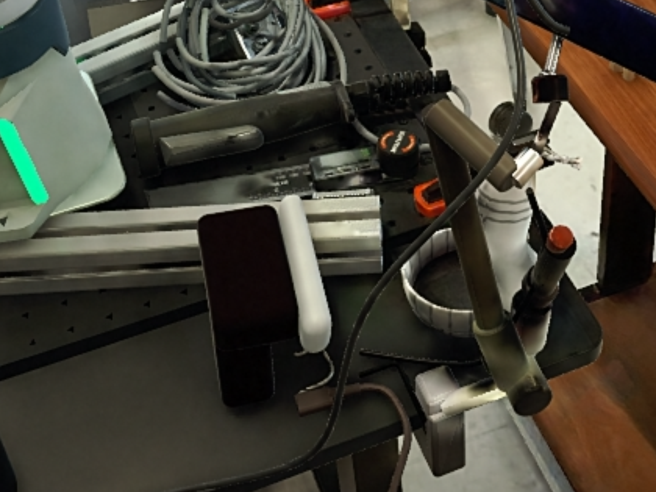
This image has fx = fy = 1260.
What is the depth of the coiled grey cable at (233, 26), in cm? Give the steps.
True span: about 12.3 cm
Endpoints: (159, 42), (309, 10)
Apparent span = sqrt((309 - 159)^2 + (42 - 10)^2) = 153 px
Distance = focal length * true span / apparent span = 1260 * 12.3 / 153 = 101.3 cm
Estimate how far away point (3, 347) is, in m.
0.825
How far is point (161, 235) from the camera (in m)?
0.850
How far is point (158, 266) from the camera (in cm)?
86.4
